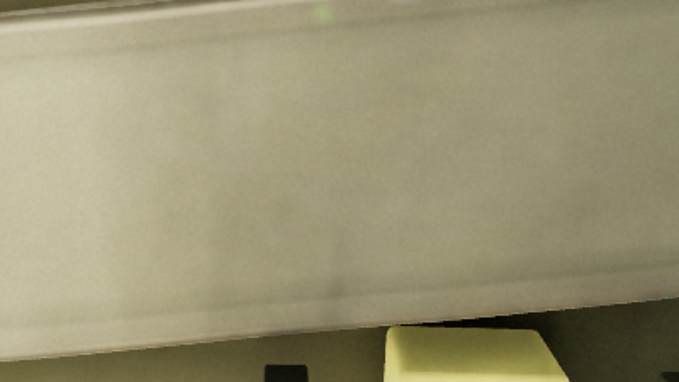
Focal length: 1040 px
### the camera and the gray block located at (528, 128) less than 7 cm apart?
Nope.

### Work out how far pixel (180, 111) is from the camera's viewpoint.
14.7 cm.

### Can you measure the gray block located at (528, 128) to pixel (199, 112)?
4.7 cm.

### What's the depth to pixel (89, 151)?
14.7 cm.

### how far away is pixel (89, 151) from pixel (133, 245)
1.5 cm.

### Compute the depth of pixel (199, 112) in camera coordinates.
14.7 cm.

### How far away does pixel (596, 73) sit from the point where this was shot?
14.9 cm.

